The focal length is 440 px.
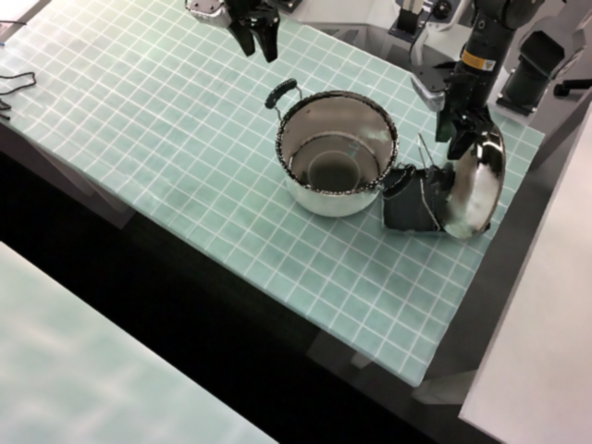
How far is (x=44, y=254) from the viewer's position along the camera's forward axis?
5.544 ft

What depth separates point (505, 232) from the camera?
65.02 inches

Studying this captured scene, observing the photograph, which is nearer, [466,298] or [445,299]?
[445,299]

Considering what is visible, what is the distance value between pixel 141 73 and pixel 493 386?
993mm

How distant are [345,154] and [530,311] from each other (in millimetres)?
466

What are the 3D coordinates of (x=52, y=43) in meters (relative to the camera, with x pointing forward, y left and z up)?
(1.098, 0.603, 0.443)

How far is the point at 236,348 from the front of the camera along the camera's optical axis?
5.026 feet

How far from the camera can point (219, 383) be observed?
58.68 inches

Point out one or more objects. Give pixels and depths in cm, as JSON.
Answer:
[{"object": "silver pot", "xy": [303, 154], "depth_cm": 94.8}]

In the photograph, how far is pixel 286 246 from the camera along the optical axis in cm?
87.3

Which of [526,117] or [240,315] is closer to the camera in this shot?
[526,117]

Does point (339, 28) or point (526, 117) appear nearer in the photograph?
point (526, 117)

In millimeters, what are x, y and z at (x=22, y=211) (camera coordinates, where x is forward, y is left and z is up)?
(1764, 1087, 42)

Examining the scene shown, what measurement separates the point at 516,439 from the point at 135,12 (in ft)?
4.082

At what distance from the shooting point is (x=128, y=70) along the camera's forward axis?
3.464 feet

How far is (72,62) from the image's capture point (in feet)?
3.515

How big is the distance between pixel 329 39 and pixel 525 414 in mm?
885

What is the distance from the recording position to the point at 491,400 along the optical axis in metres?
0.756
